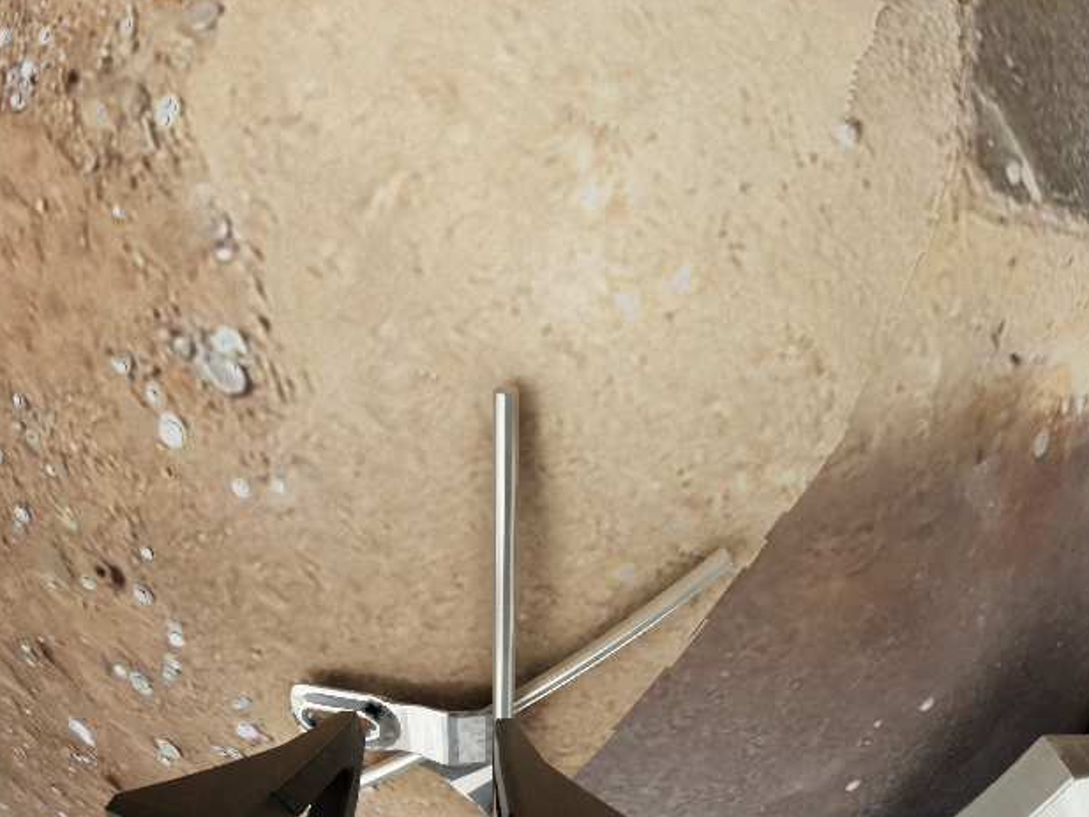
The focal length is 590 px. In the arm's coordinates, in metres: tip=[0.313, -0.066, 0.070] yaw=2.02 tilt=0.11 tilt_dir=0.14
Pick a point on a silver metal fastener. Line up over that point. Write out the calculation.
Silver metal fastener: at (412, 731)
Spot straight below the gripper: (451, 611)
Gap right in the image ≈ -0.015 m
Gap up in the image ≈ -0.049 m
Image right, in the arm's axes = (cos(yaw), sin(yaw)) = (cos(2.02), sin(2.02)) = (-0.434, 0.901)
Image up, in the arm's axes = (-sin(yaw), cos(yaw)) = (-0.901, -0.434)
Move = gap right * image right + gap up * image up = -0.015 * (-0.434, 0.901) + (-0.049) * (-0.901, -0.434) = (0.051, 0.008) m
Target = tip + move = (0.313, -0.066) + (0.051, 0.008) = (0.364, -0.058) m
Distance to move = sqrt(0.051^2 + 0.008^2) = 0.052 m
Lined up before moving (within 0.02 m)? 0.052 >= 0.02, so no
